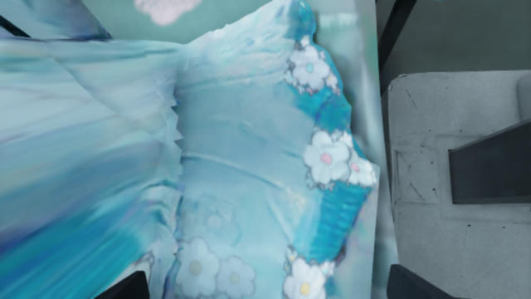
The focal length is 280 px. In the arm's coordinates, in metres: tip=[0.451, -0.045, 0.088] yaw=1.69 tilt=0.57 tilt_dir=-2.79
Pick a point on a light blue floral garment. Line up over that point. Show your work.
Light blue floral garment: at (260, 236)
Where the gripper would land: (271, 272)
Offset right in the picture ≈ -0.004 m
Offset up in the picture ≈ 0.015 m
Picture right, in the arm's axes = (cos(yaw), sin(yaw)) = (cos(1.69), sin(1.69)) = (-0.119, 0.993)
Picture up, in the arm's axes = (-sin(yaw), cos(yaw)) = (-0.993, -0.119)
Move = offset right × picture right + offset up × picture up = -0.004 × (-0.119, 0.993) + 0.015 × (-0.993, -0.119) = (-0.014, -0.006) m
New position = tip + move = (0.451, -0.045) + (-0.014, -0.006) = (0.437, -0.051) m
Distance to move = √((-0.014)² + (-0.006)²) = 0.015 m
Lined up before moving (within 0.02 m)? 0.015 < 0.02, so yes
